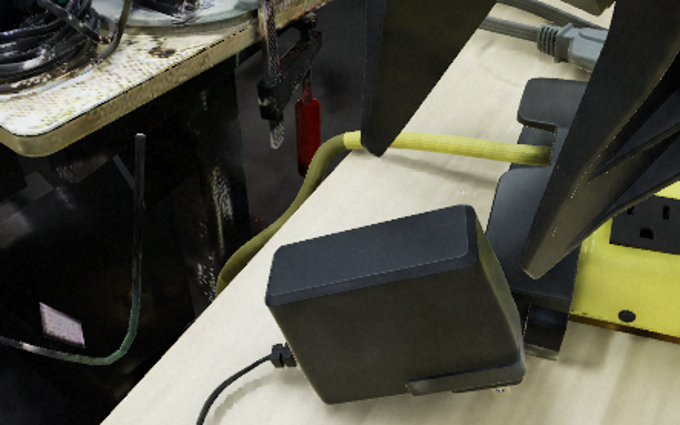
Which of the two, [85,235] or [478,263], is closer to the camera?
[478,263]

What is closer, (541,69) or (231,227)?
(541,69)

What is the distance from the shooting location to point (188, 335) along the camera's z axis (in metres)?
0.32

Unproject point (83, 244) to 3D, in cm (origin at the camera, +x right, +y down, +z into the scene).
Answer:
(-45.7, 5.7, 132.7)

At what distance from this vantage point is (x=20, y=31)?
0.47 metres

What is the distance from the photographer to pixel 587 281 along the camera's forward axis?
12.09 inches

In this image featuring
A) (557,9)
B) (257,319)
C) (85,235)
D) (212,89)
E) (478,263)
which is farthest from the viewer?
(85,235)

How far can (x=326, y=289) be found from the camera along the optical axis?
25.1 centimetres

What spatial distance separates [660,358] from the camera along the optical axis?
30.7 centimetres

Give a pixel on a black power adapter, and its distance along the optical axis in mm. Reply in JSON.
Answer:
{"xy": [409, 336], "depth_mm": 259}

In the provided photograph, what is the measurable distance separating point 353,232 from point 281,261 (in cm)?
2.8

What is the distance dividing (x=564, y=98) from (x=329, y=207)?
12.6cm

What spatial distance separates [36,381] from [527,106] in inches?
47.97

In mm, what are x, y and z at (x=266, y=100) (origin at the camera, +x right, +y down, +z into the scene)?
(-58, -88, 594)

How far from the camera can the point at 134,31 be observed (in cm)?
55.0

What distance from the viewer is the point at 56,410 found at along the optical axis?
4.249ft

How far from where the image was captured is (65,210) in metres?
1.40

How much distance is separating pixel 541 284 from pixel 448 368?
2.04 inches
